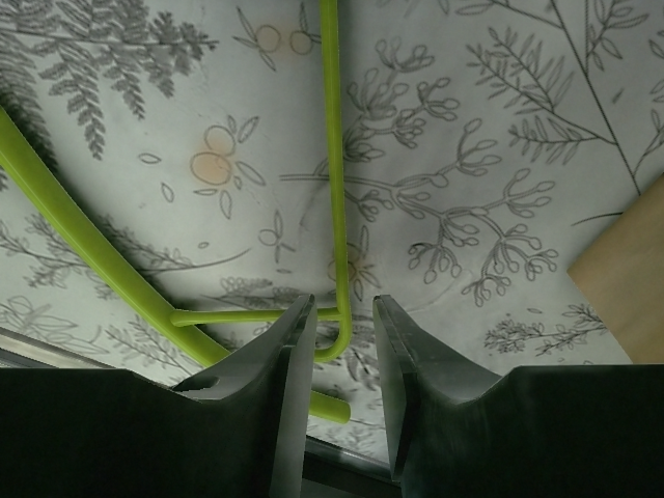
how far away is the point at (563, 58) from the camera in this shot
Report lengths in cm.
Approximately 12.3 centimeters.
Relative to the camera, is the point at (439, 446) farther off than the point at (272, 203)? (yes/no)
No.
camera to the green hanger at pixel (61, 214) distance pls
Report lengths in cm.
Approximately 14.0 centimeters.
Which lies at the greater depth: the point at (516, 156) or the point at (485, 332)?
The point at (485, 332).
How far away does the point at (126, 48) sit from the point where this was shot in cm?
Approximately 12.4 centimeters.
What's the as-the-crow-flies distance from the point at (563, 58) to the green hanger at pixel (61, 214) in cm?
Approximately 15.7 centimeters.
